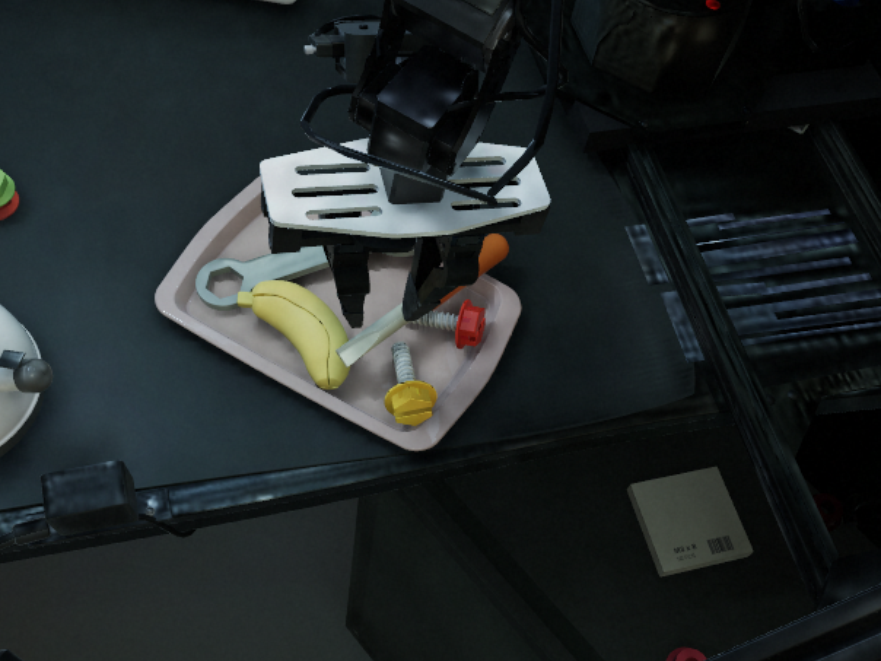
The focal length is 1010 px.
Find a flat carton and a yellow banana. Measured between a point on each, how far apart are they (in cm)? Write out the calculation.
Flat carton: pixel (695, 533), depth ≈ 80.8 cm
Yellow banana: pixel (320, 353), depth ≈ 64.0 cm
Gap across the image ≈ 31.2 cm
Depth gap = 80.8 − 64.0 = 16.8 cm
Distance = √(gap across the image² + depth gap²) = √(31.2² + 16.8²) = 35.4 cm
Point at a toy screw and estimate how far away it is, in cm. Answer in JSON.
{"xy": [414, 401], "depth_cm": 63.1}
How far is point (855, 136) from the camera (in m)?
0.932
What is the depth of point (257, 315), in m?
0.664
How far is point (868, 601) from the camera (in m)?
0.293
